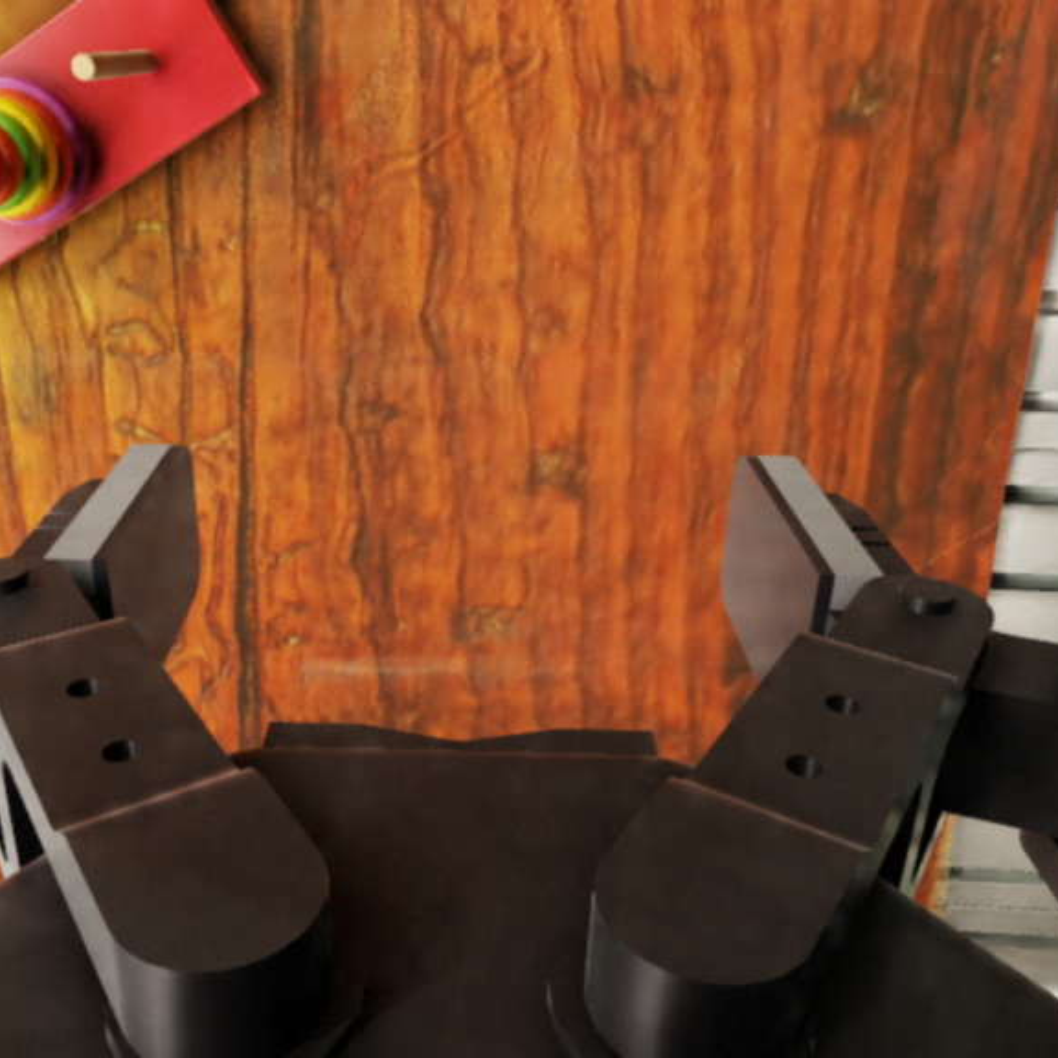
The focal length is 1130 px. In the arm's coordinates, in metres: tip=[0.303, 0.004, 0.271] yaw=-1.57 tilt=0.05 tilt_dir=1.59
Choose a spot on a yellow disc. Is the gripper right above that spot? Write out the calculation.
Yellow disc: at (46, 160)
Going straight down, the gripper lands at: (500, 188)
Offset right in the image ~ -0.159 m
Offset up in the image ~ 0.010 m
Image right, in the arm's axes = (cos(yaw), sin(yaw)) = (cos(-1.57), sin(-1.57)) = (0.001, -1.000)
Image up, in the arm's axes = (-sin(yaw), cos(yaw)) = (1.000, 0.001)
Move = offset right * image right + offset up * image up = -0.159 * (0.001, -1.000) + 0.010 * (1.000, 0.001) = (0.010, 0.159) m
Goal = tip + move = (0.303, 0.004) + (0.010, 0.159) = (0.313, 0.163) m
Distance to move = sqrt(0.010**2 + 0.159**2) = 0.159 m
Lined up (within 0.02 m)? 0.159 >= 0.02, so no
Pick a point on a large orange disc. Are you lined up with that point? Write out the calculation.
Large orange disc: at (65, 179)
Going straight down, the gripper lands at: (500, 188)
Offset right in the image ~ -0.157 m
Offset up in the image ~ 0.003 m
Image right, in the arm's axes = (cos(yaw), sin(yaw)) = (cos(-1.57), sin(-1.57)) = (0.001, -1.000)
Image up, in the arm's axes = (-sin(yaw), cos(yaw)) = (1.000, 0.001)
Move = offset right * image right + offset up * image up = -0.157 * (0.001, -1.000) + 0.003 * (1.000, 0.001) = (0.003, 0.157) m
Goal = tip + move = (0.303, 0.004) + (0.003, 0.157) = (0.306, 0.161) m
Distance to move = sqrt(0.003**2 + 0.157**2) = 0.157 m
Lined up (within 0.02 m)? 0.157 >= 0.02, so no
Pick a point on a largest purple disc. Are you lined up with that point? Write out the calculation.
Largest purple disc: at (59, 103)
Going straight down, the gripper lands at: (500, 188)
Offset right in the image ~ -0.160 m
Offset up in the image ~ 0.028 m
Image right, in the arm's axes = (cos(yaw), sin(yaw)) = (cos(-1.57), sin(-1.57)) = (0.001, -1.000)
Image up, in the arm's axes = (-sin(yaw), cos(yaw)) = (1.000, 0.001)
Move = offset right * image right + offset up * image up = -0.160 * (0.001, -1.000) + 0.028 * (1.000, 0.001) = (0.028, 0.160) m
Goal = tip + move = (0.303, 0.004) + (0.028, 0.160) = (0.331, 0.164) m
Distance to move = sqrt(0.028**2 + 0.160**2) = 0.162 m
Lined up (within 0.02 m)? 0.162 >= 0.02, so no
